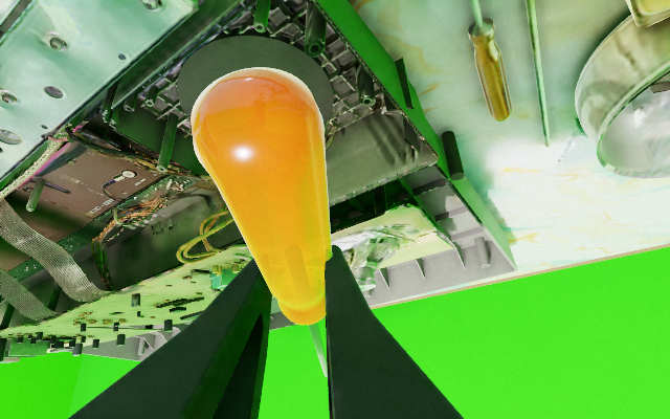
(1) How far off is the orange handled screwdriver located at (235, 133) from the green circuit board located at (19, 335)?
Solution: roughly 546 millimetres
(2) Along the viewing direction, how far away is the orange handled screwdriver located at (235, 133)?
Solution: roughly 49 millimetres
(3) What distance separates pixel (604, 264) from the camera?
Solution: roughly 702 millimetres
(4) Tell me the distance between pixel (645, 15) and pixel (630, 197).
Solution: roughly 270 millimetres
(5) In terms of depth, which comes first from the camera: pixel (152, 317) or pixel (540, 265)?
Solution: pixel (152, 317)
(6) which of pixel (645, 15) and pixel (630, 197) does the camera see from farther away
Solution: pixel (630, 197)
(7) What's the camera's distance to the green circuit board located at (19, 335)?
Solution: roughly 451 millimetres
